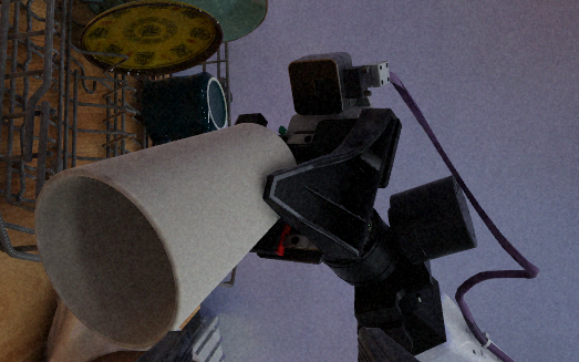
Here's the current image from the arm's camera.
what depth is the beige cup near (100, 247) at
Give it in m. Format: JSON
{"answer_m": 0.308}
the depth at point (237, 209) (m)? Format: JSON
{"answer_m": 0.285}
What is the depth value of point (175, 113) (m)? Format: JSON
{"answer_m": 0.738}
